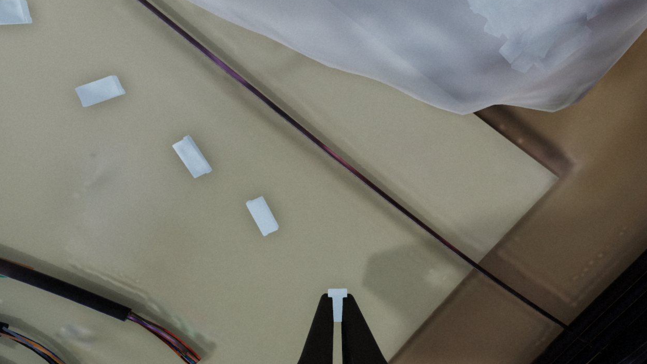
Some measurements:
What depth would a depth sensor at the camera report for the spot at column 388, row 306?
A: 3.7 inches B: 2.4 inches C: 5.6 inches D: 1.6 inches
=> C
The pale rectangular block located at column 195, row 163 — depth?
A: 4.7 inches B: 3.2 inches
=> A
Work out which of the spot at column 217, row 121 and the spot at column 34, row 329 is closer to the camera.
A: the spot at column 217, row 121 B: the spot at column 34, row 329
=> A
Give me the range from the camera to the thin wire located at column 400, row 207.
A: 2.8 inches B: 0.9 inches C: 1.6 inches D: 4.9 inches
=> D
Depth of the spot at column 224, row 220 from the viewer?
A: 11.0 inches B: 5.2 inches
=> B
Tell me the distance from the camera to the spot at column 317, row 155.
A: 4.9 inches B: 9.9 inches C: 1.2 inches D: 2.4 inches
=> A
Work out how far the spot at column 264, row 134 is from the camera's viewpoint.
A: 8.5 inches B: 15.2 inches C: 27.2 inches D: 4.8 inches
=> D
